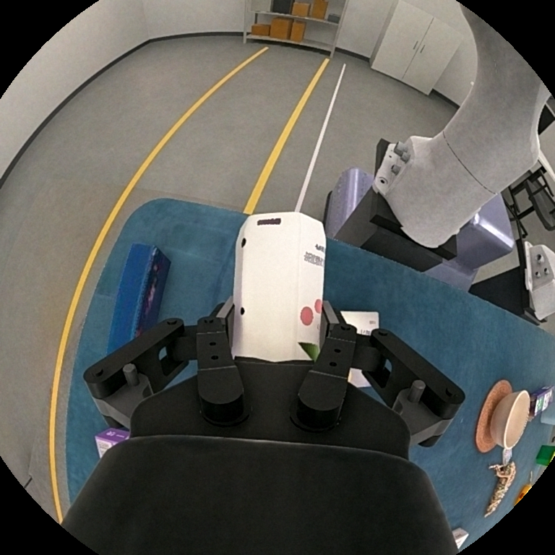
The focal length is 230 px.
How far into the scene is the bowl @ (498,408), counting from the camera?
Approx. 22.4 cm

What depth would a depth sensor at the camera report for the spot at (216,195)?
Approx. 111.5 cm

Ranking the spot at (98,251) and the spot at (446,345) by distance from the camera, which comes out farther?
The spot at (98,251)

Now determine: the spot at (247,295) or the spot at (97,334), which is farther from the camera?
The spot at (97,334)

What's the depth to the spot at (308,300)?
Approx. 12.2 cm

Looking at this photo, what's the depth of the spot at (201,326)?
Approx. 10.2 cm

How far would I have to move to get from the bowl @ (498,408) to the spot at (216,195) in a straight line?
Approx. 133.4 cm

